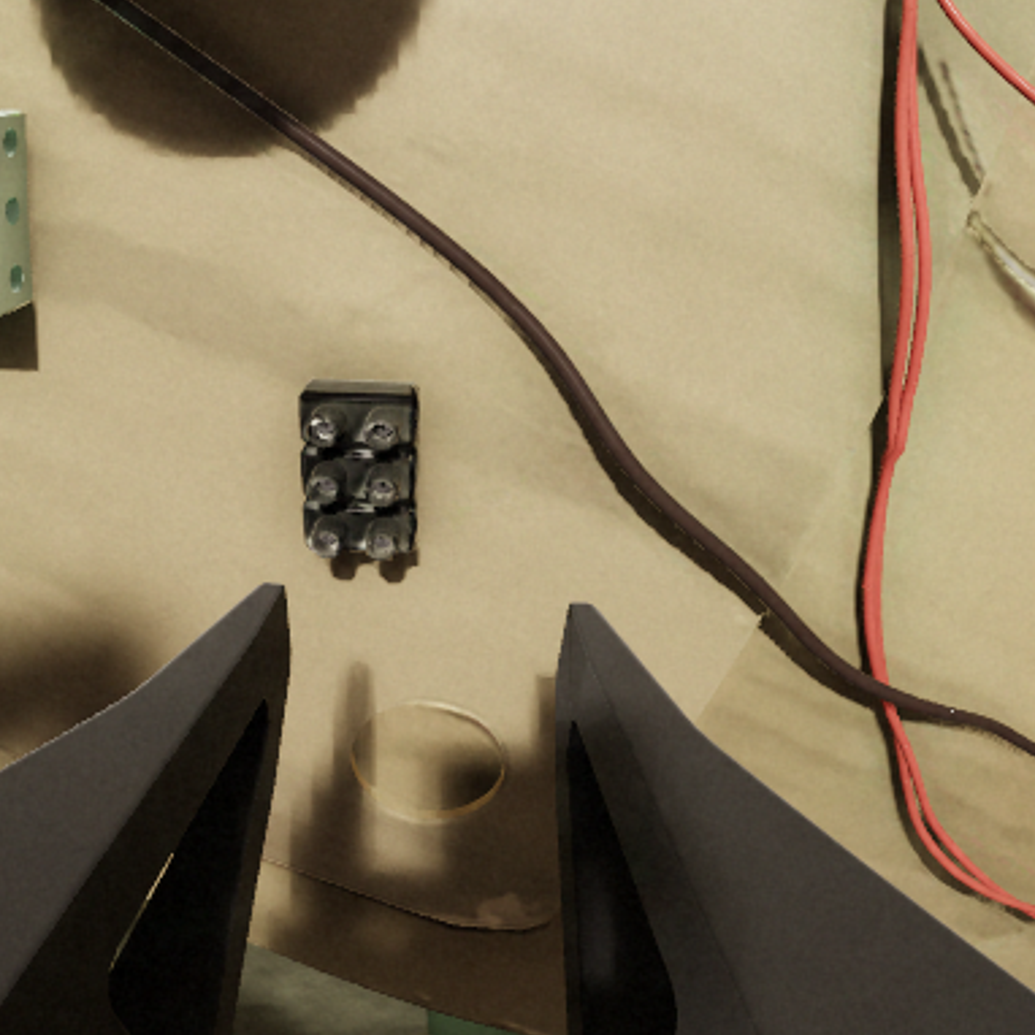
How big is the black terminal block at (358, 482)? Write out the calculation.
Physical size ≈ 3.2 cm
Edges: (358, 379), (358, 552)
Size in pixels = 552 − 379 = 173 px
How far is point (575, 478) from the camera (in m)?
0.167
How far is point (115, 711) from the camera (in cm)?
6.9
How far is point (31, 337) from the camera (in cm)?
16.0
